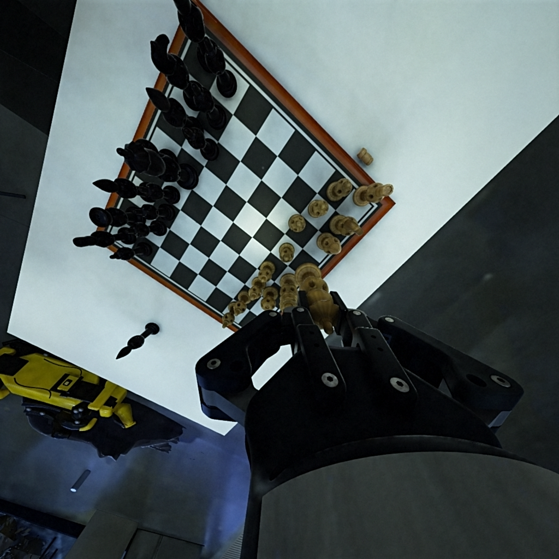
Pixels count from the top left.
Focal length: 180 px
How far do the fingertips need to slide left or right to match up with the black rook at (105, 242), in inches? Roughly is fine. Answer: Left 12 in
Exercise: find the lateral displacement from the fingertips to the black pawn at (148, 190). I need it in inches. Roughly is fine. Answer: Left 8 in
Need the vertical delta between the gripper's pointing axis and the black pawn at (148, 190) in tool coordinates. I need it in inches. Roughly is fine. Answer: Up 4 in
Guess how far the black pawn at (148, 190) is from the lens. I need it in inches. Roughly is fine. Answer: Roughly 9 in
What's the approach-axis offset to the black rook at (105, 242) from the fingertips, in inches? Roughly is fine. Answer: Roughly 4 in
